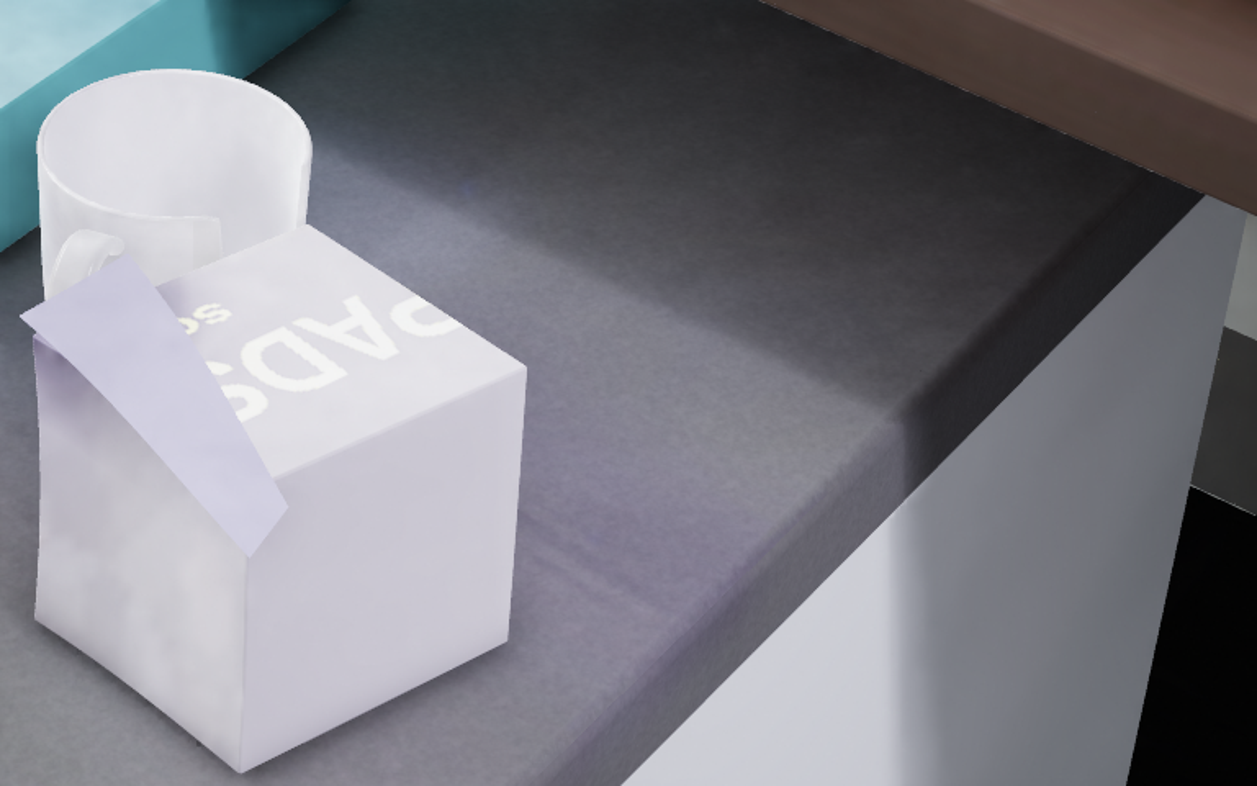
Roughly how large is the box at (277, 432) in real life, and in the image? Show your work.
Actual size ~ 12.9 cm
Edge pixels: (268, 240), (293, 748)
Size in pixels = sqrt((293 - 268)**2 + (748 - 240)**2) = 509 px
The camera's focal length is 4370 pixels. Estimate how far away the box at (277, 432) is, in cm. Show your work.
Depth = focal length * actual size / size in pixels = 4370 * 12.9 / 509 = 110.8 cm
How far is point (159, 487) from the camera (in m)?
1.068
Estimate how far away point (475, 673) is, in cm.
113.6
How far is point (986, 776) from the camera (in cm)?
147.1
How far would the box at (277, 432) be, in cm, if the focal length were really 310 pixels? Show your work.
Depth = focal length * actual size / size in pixels = 310 * 12.9 / 509 = 7.9 cm
